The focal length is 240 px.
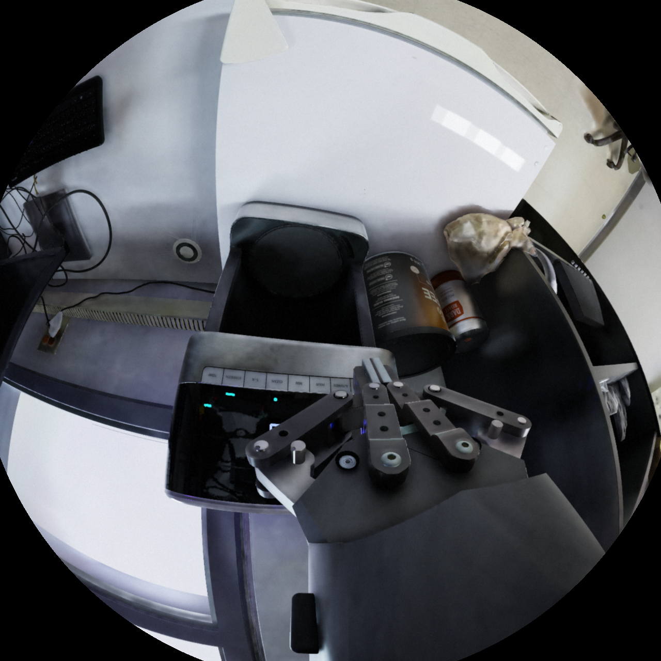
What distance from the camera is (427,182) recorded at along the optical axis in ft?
0.948

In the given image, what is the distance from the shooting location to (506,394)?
1.114 feet

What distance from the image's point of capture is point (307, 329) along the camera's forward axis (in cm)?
39.5

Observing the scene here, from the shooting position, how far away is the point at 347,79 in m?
0.172

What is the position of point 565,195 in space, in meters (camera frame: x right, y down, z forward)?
(1.576, -0.901, 0.901)

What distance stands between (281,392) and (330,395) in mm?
68

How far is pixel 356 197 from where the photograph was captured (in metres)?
0.315

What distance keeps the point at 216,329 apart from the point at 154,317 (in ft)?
1.310

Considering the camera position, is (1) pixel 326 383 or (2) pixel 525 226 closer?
(1) pixel 326 383

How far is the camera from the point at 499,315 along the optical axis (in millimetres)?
374

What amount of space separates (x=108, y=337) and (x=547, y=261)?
105.3cm

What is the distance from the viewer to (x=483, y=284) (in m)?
0.417

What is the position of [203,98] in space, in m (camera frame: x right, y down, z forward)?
(-0.213, -0.389, 0.235)

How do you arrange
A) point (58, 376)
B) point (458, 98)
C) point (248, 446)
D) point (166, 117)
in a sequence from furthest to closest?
point (58, 376) → point (166, 117) → point (458, 98) → point (248, 446)

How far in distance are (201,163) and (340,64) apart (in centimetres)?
31.9

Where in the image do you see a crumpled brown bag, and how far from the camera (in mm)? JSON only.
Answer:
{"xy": [468, 246], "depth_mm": 328}

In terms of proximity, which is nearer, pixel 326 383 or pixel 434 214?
pixel 326 383

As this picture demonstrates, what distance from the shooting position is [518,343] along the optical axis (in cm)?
32.6
